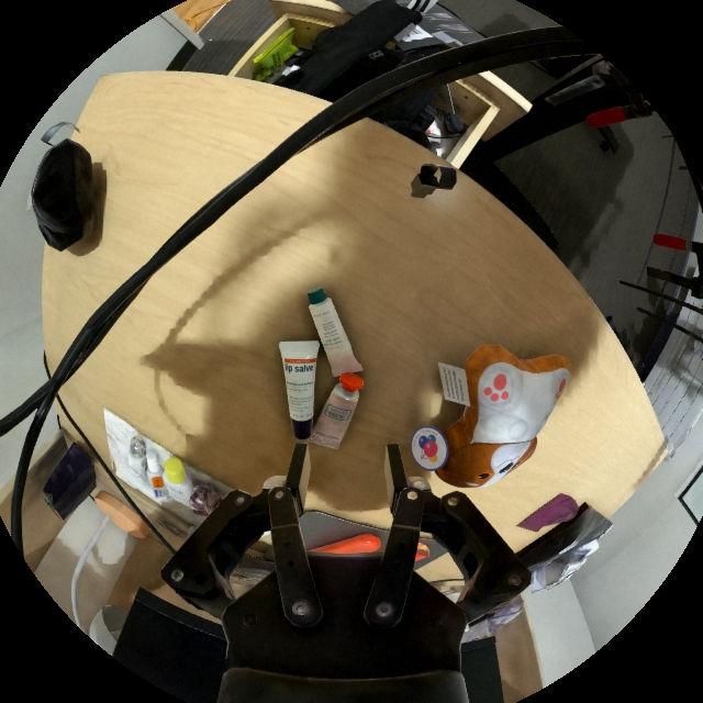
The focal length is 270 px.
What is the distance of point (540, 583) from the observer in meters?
0.317

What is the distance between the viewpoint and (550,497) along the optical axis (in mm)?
282

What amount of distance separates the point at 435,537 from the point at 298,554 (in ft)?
0.231

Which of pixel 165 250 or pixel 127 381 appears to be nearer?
pixel 165 250

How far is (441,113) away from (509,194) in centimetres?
61.3

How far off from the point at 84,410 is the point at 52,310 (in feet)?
0.501

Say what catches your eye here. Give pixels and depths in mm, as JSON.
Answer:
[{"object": "purple cloth", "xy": [558, 513], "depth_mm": 291}, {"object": "green pouch", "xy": [264, 63], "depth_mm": 194}, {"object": "white tube", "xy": [339, 349], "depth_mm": 187}]

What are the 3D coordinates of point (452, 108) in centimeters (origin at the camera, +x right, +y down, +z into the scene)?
(11.8, -28.7, 20.6)

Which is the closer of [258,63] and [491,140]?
[258,63]

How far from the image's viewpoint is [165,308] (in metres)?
0.186

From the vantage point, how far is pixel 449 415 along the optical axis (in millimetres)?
219

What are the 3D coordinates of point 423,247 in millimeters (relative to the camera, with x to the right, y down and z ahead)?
(48, -70, 166)

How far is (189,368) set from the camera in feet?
0.682

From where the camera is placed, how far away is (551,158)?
66.6 cm

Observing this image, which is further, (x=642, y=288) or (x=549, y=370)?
(x=642, y=288)

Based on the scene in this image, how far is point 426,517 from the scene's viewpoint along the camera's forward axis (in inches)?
4.00

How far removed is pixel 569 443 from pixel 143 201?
1.663 feet

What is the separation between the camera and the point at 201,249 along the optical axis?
16.8cm
